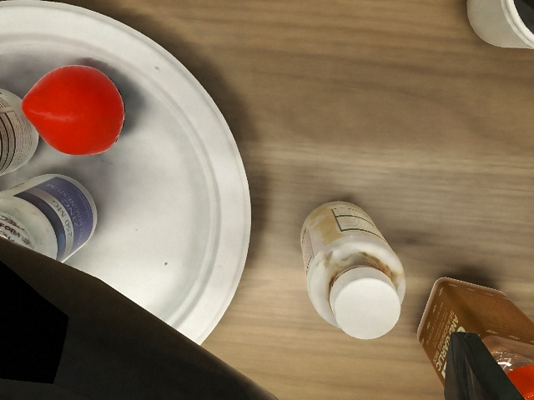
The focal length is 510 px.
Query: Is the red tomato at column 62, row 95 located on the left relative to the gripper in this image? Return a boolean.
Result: True
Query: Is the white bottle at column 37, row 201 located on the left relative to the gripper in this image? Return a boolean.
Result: True
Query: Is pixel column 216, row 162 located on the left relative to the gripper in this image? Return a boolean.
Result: True
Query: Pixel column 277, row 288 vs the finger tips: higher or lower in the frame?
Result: Higher.
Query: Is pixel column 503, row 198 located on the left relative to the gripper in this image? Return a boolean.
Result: False
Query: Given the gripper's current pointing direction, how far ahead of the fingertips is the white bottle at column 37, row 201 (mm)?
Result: 88 millimetres.
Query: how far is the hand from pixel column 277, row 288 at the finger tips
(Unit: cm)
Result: 14.3 centimetres.
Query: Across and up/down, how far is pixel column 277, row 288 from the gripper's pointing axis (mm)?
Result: Left 3 millimetres, down 51 millimetres.
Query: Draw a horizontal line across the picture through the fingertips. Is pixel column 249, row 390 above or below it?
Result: Below.
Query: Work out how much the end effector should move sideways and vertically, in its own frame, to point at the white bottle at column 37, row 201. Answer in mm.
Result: Left 115 millimetres, up 17 millimetres.
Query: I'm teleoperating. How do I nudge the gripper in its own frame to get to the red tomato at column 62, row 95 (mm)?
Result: Left 102 millimetres, up 65 millimetres, forward 98 millimetres.
